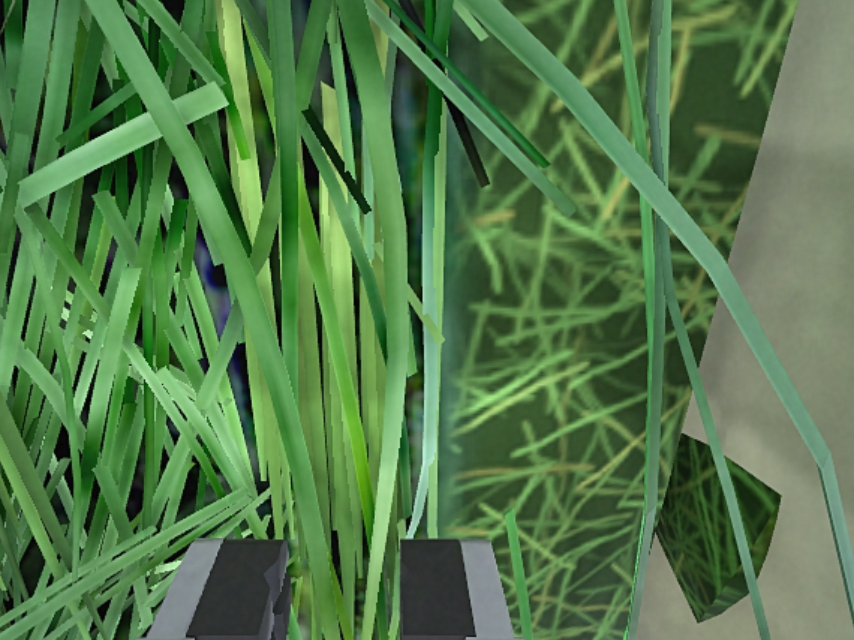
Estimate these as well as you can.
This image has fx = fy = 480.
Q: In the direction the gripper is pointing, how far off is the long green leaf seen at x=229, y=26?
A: ~7.1 cm
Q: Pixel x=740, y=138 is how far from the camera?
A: ~14.8 cm
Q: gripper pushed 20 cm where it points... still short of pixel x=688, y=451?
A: No
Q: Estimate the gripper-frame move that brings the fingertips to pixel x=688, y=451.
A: 13.5 cm to the right / 6.3 cm down / 10.7 cm forward
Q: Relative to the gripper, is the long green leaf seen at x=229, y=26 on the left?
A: Yes
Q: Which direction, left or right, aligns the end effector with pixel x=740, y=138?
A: Right
